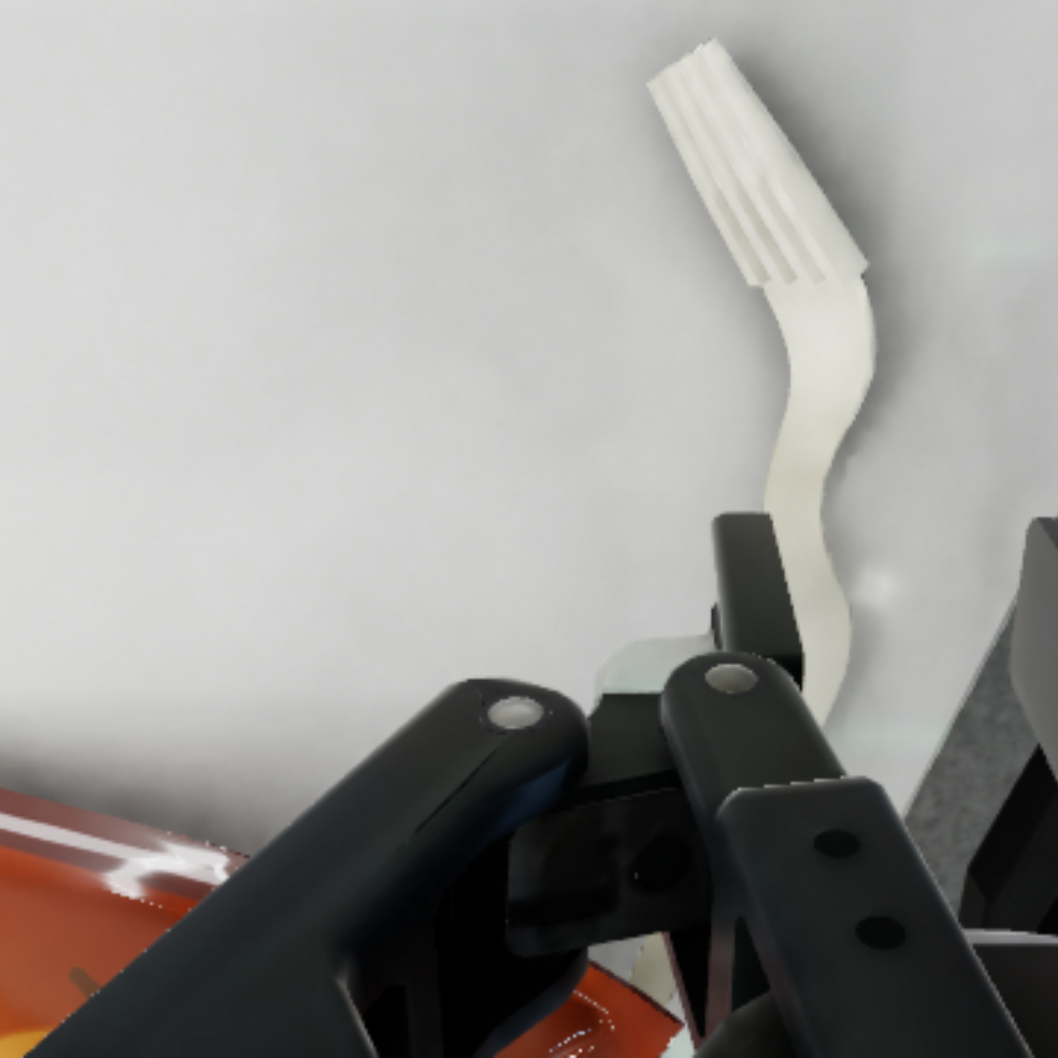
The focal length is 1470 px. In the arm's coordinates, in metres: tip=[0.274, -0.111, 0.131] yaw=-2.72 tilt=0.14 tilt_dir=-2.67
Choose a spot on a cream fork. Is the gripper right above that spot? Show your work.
Cream fork: at (768, 233)
Where the gripper would land: (816, 489)
Error right in the image ≈ -0.009 m
Error up in the image ≈ 0.036 m
Image right, in the arm's axes = (cos(yaw), sin(yaw)) = (cos(-2.72), sin(-2.72)) = (-0.912, -0.409)
Image up, in the arm's axes = (-sin(yaw), cos(yaw)) = (0.409, -0.912)
Move = error right × image right + error up × image up = -0.009 × (-0.912, -0.409) + 0.036 × (0.409, -0.912) = (0.023, -0.029) m
Target = tip + move = (0.274, -0.111) + (0.023, -0.029) = (0.297, -0.140) m
Length of the move = √(0.023² + (-0.029)²) = 0.037 m
Lined up (within 0.02 m)? 0.037 ≥ 0.02, so no
